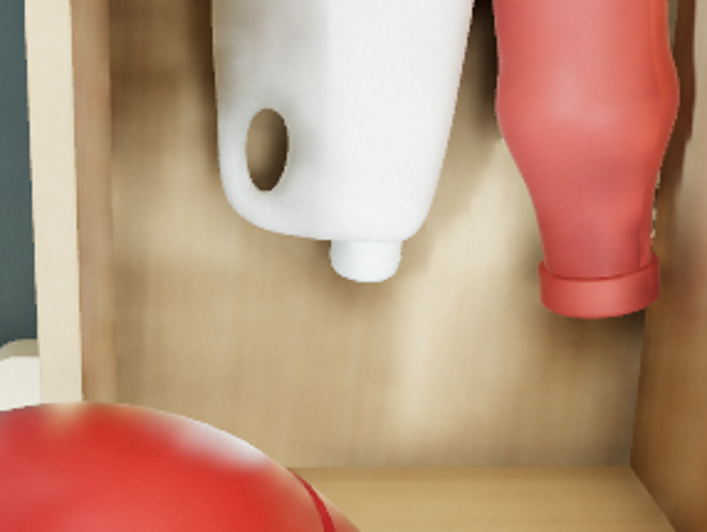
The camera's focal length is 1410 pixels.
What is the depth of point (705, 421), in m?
0.23
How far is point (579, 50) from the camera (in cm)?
22.0
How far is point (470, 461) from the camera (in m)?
0.27
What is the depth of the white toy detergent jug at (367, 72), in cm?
22.4
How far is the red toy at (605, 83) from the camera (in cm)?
21.9
